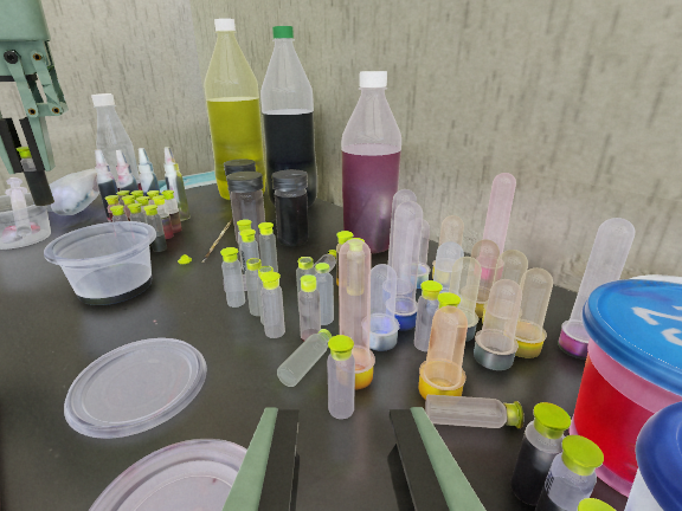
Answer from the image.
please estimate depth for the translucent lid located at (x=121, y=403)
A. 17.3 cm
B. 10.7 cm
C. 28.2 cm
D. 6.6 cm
C
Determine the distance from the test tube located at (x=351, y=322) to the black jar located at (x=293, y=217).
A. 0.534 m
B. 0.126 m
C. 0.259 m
C
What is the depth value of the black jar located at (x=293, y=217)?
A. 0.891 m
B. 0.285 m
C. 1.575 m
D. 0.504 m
D
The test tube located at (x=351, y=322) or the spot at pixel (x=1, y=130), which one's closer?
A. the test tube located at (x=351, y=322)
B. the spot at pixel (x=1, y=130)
A
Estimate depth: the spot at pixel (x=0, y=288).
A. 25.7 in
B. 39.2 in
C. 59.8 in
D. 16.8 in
D
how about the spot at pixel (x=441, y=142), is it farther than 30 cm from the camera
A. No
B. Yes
B
